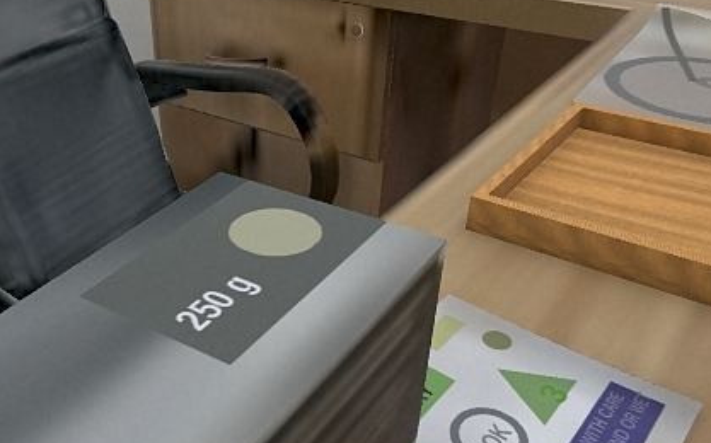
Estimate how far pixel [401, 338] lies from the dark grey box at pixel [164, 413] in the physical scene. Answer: 73 mm
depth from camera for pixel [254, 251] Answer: 201 mm
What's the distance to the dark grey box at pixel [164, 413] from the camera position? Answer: 148 mm
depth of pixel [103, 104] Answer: 1035 mm
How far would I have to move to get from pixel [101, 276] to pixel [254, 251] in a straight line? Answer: 40 mm
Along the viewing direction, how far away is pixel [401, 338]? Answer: 203 mm
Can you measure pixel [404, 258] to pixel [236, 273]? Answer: 42 mm
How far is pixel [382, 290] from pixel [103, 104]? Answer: 930 mm
